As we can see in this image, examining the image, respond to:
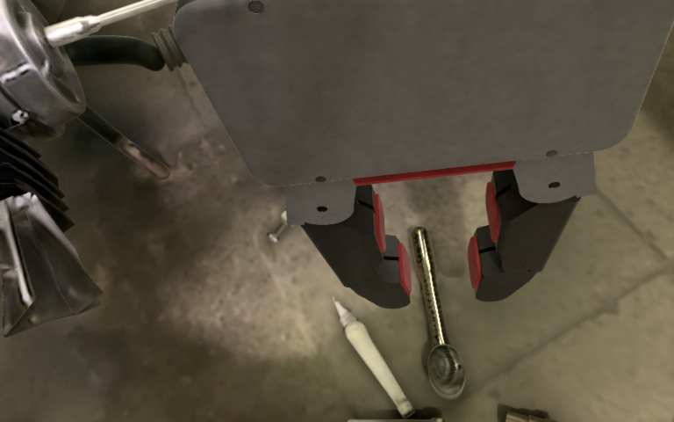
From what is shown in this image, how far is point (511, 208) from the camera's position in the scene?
328 mm

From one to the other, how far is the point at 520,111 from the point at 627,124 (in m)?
0.050

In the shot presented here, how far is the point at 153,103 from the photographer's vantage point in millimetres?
720

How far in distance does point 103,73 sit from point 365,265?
0.558 m

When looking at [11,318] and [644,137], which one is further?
[644,137]

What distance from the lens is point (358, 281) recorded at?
15.58 inches

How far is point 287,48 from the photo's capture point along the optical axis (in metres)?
0.212

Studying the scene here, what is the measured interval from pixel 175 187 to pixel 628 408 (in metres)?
0.484

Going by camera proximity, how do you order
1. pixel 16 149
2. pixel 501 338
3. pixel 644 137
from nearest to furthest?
pixel 16 149 → pixel 501 338 → pixel 644 137

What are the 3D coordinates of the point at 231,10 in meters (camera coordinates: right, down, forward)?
(-0.036, -0.068, 0.197)

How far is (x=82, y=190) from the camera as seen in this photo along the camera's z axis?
0.669 m

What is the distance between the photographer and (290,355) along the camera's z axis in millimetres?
519

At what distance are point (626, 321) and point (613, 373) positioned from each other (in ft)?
0.151

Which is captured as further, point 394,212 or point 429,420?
point 394,212

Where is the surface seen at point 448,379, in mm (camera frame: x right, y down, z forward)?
(89, 134, 461)

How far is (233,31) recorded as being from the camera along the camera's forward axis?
205mm

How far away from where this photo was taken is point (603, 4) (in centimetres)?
19.6
